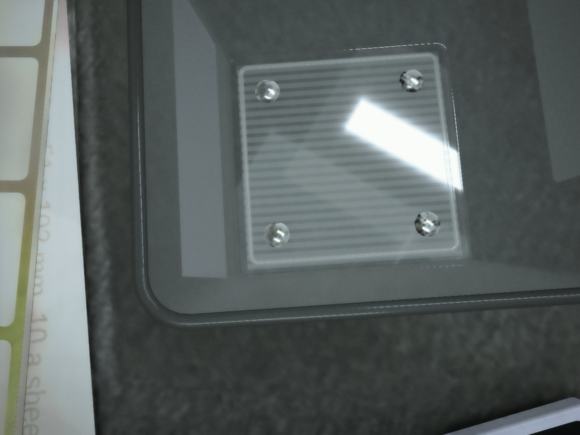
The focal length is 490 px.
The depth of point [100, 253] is 17.1 cm.
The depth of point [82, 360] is 16.3 cm.
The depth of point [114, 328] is 16.7 cm.
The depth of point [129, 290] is 16.9 cm.
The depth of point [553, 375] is 16.3 cm.
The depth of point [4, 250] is 16.9 cm.
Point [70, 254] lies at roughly 16.8 cm from the camera.
